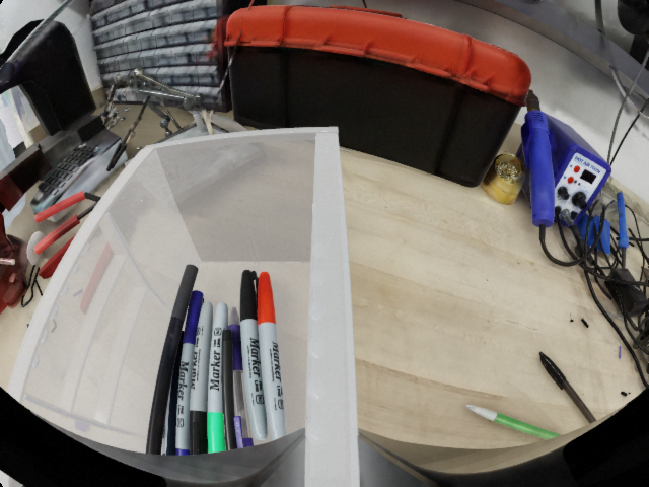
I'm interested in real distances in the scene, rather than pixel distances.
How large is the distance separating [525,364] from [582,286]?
192 millimetres

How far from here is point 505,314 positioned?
237 mm

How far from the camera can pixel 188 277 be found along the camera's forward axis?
0.20 m

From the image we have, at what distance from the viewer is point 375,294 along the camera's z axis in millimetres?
245

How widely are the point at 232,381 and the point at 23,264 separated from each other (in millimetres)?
332

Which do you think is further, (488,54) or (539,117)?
(539,117)

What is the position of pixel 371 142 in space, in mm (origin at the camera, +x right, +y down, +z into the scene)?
(70, -151, 392)

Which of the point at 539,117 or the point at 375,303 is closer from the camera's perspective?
the point at 375,303

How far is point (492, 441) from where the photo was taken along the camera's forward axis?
0.15m

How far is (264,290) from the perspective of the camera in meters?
0.21

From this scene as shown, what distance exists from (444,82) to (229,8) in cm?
39.7

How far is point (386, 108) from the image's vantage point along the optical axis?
1.132 ft

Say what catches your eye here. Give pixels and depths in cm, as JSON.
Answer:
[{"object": "blue heat gun", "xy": [544, 171], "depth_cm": 27.8}, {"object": "marker", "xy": [198, 390], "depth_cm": 15.5}, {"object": "crimping pliers", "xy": [71, 221], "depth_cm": 23.5}]

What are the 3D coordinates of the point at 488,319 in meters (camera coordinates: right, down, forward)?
(0.161, 0.074, 0.233)

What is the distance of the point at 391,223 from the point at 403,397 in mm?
189

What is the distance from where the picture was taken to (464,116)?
0.31 meters

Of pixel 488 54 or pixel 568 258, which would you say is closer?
pixel 488 54

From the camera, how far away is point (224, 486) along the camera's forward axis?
16 millimetres
